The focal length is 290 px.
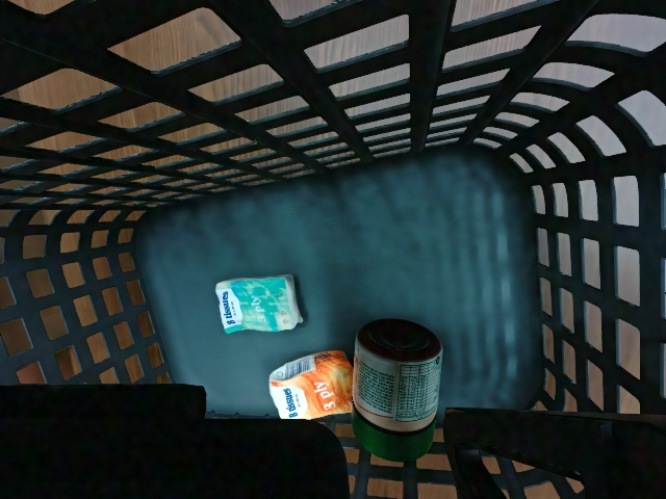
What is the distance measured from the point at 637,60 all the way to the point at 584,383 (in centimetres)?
17.0

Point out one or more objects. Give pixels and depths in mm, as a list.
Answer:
- jar (386, 369): 197 mm
- green tissue pack (270, 312): 258 mm
- grey plastic basket (413, 210): 234 mm

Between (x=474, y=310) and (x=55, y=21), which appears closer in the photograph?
(x=55, y=21)

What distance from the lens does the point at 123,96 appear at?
3.07 inches

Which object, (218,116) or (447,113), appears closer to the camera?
(218,116)

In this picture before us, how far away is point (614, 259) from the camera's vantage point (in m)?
0.132

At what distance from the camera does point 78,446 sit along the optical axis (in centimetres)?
2.9

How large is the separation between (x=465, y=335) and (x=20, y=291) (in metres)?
0.349

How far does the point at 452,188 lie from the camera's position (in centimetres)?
22.4

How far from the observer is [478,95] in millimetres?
118

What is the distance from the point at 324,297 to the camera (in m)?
0.270

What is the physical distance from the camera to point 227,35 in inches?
10.58

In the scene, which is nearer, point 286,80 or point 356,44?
point 286,80

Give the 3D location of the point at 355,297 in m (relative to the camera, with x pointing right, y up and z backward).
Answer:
(0.020, -0.044, -0.263)

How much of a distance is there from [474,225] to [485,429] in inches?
7.04

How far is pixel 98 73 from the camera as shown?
0.064 metres

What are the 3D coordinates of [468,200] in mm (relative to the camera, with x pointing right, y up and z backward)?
(105, 38, -222)

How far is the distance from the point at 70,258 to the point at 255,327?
165 millimetres
